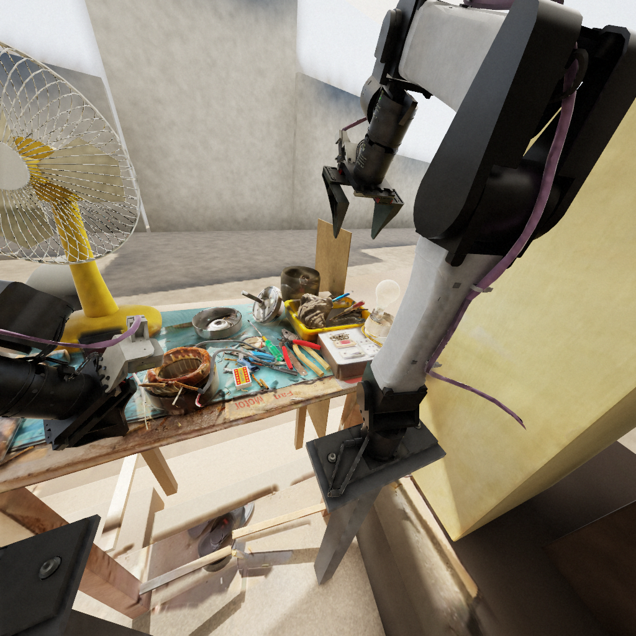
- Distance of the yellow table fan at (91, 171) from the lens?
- 41.7 centimetres
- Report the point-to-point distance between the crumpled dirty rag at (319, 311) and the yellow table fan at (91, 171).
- 55.0 centimetres
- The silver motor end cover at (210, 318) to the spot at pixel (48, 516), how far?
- 48.5 centimetres
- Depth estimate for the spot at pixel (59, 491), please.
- 125.9 centimetres
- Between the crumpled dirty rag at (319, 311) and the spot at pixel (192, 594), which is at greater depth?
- the spot at pixel (192, 594)
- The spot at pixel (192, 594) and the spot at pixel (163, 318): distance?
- 96.0 centimetres
